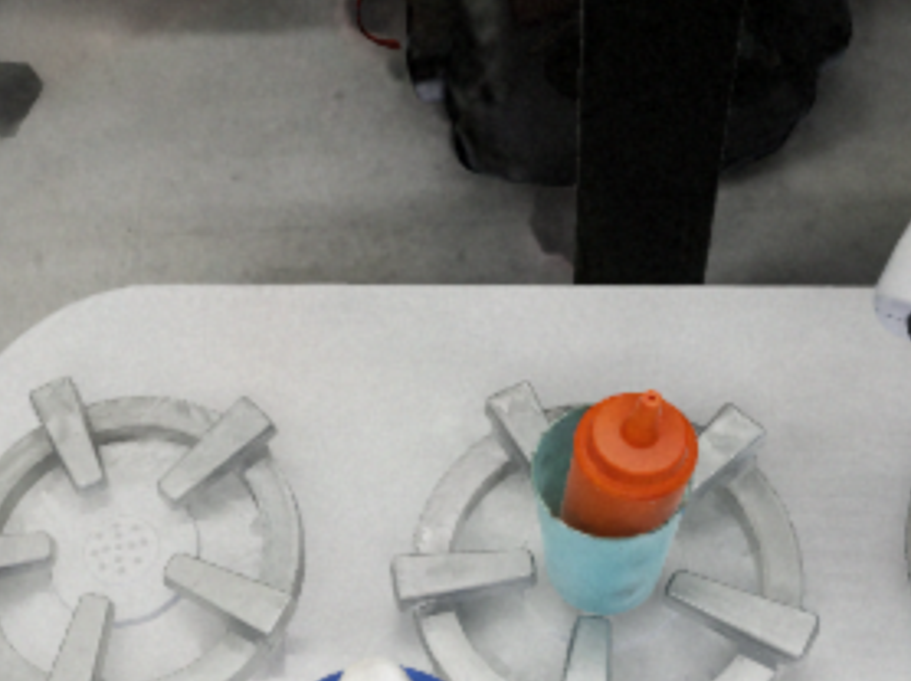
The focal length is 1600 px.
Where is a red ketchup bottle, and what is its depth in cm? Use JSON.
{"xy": [650, 460], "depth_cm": 45.4}
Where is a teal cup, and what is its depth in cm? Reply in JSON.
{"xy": [575, 574], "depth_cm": 50.8}
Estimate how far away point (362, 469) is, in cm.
59.0
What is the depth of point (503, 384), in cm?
59.8
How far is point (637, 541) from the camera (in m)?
0.47
